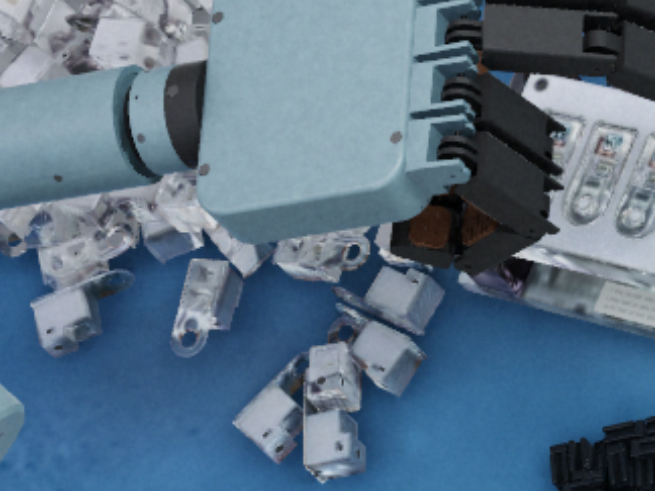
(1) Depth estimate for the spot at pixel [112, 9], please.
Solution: 2.14 m
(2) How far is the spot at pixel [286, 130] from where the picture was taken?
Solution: 1.86 m
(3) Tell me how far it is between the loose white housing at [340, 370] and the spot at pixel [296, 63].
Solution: 0.23 m
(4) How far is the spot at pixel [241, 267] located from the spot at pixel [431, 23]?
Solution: 0.30 m
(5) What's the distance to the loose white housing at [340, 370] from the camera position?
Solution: 2.06 m
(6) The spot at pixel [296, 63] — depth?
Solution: 1.87 m
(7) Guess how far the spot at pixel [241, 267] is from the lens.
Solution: 2.12 m
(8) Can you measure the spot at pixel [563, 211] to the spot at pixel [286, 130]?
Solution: 0.19 m
